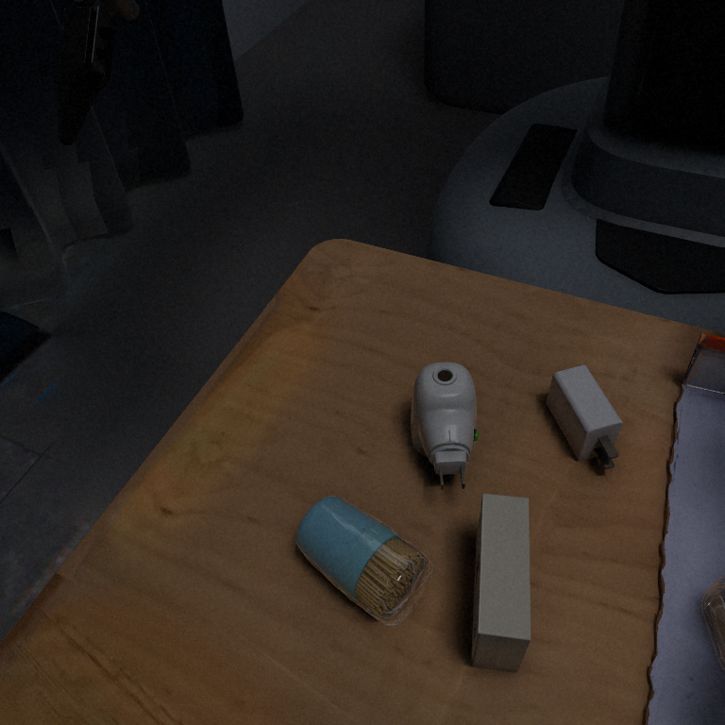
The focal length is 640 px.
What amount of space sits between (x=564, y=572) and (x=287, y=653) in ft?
0.520

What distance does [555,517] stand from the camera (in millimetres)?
380

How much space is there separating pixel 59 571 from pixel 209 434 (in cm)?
12.0

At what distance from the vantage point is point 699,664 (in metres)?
0.321

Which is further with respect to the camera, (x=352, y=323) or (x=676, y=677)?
(x=352, y=323)

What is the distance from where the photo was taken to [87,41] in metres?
0.290

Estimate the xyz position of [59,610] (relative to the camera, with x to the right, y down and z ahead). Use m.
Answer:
(-0.172, 0.141, 0.365)

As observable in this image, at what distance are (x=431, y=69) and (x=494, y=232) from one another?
77.4cm

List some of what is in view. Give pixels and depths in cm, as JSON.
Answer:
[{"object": "white long charger", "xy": [576, 409], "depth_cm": 38.7}, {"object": "light blue toothpick holder", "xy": [335, 516], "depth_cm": 34.6}, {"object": "white plug", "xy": [441, 442], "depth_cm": 37.0}, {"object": "white box", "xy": [512, 619], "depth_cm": 29.1}]

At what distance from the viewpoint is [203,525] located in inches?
15.45

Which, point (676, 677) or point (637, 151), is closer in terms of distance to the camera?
point (676, 677)

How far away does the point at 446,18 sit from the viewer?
122.2cm

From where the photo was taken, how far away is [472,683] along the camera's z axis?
1.067ft

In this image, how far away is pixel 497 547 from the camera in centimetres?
31.4

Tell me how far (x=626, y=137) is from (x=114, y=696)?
25.42 inches

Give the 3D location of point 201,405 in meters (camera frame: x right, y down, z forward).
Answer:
(-0.113, 0.030, 0.452)

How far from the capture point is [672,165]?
61.8cm

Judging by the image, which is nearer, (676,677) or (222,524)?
(676,677)
